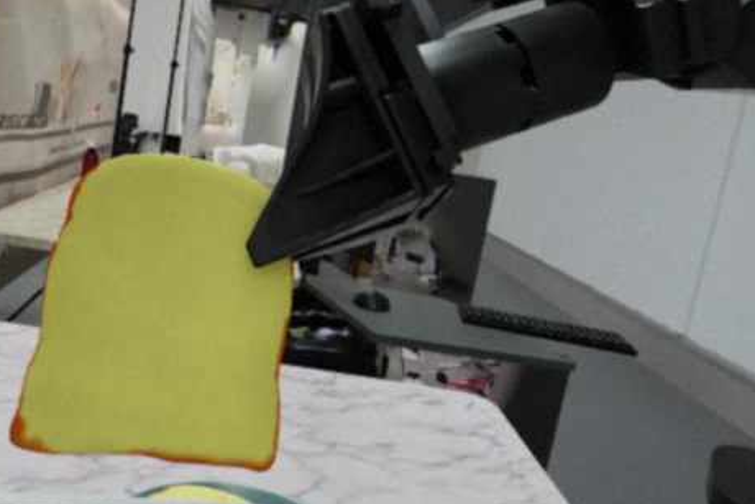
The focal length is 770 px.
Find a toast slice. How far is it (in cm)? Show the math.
Pixel: (183, 304)
Endpoints: (142, 456), (171, 155)
Apparent size = sqrt((171 - 142)**2 + (456 - 155)**2) = 302 px
Actual size ~ 13.0 cm
Distance from the camera = focal length * actual size / apparent size = 770 * 13.0 / 302 = 33.1 cm
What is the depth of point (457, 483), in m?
0.766
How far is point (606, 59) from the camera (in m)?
0.380
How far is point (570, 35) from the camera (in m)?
0.375
